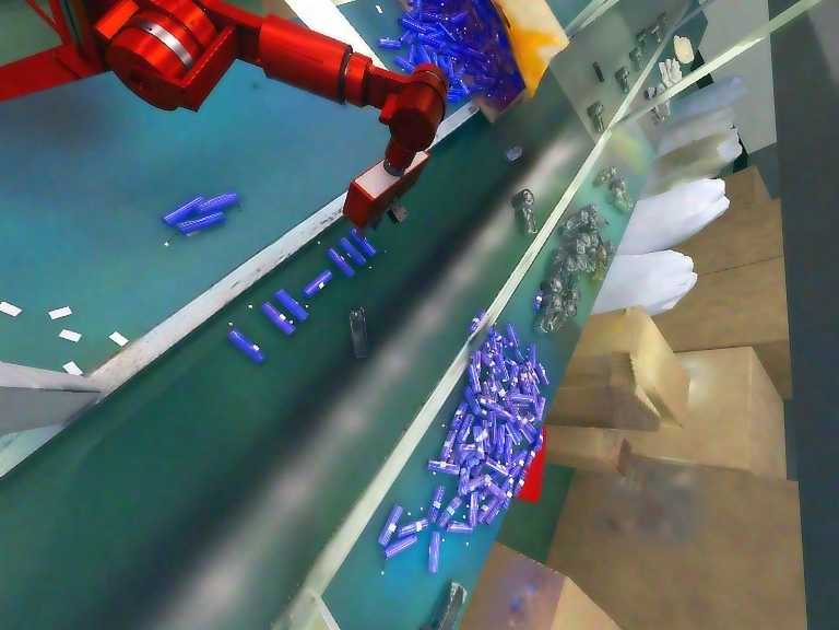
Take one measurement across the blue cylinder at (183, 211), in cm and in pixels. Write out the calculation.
Physical span ≈ 6.9 cm
Edge pixels: (164, 223), (204, 199)
Apparent span = sqrt((204 - 164)^2 + (223 - 199)^2) = 47 px
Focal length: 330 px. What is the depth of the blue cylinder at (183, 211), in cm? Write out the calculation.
Distance from the camera = focal length * physical span / apparent span = 330 * 6.9 / 47 = 48.4 cm
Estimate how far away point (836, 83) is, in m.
0.665
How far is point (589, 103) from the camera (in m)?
1.530
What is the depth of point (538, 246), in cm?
107.2
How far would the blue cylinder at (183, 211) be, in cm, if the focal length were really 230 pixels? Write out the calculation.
Distance from the camera = focal length * physical span / apparent span = 230 * 6.9 / 47 = 33.8 cm
